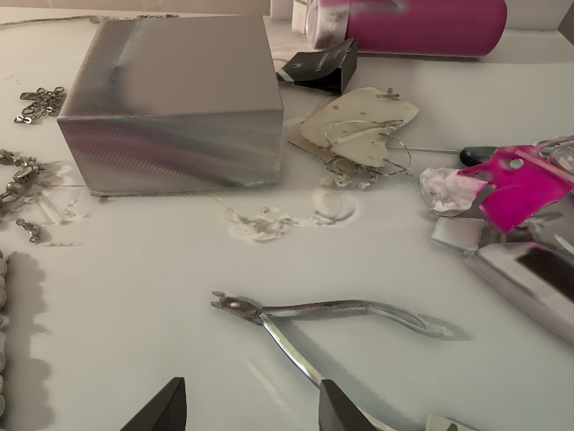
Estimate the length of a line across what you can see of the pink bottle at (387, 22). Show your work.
Real size ≈ 16.5 cm
Opposite edges: (306, 20), (504, 27)
Apparent size = √((504 − 306)² + (27 − 20)²) = 198 px
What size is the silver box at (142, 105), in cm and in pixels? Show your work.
Real size ≈ 11.7 cm
Opposite edges: (60, 110), (281, 97)
Apparent size = √((281 − 60)² + (110 − 97)²) = 221 px
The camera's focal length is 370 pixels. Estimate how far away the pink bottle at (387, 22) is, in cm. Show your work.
Distance from the camera = focal length × real size ÷ apparent size = 370 × 16.5 ÷ 198 = 30.8 cm
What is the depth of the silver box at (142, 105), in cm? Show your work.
Distance from the camera = focal length × real size ÷ apparent size = 370 × 11.7 ÷ 221 = 19.6 cm
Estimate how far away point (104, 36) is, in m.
0.250
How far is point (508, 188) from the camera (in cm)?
19.4
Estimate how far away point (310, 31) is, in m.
0.334
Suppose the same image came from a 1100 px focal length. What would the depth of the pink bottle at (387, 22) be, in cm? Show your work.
Distance from the camera = focal length × real size ÷ apparent size = 1100 × 16.5 ÷ 198 = 91.7 cm
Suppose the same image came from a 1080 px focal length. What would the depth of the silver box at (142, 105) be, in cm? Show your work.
Distance from the camera = focal length × real size ÷ apparent size = 1080 × 11.7 ÷ 221 = 57.2 cm
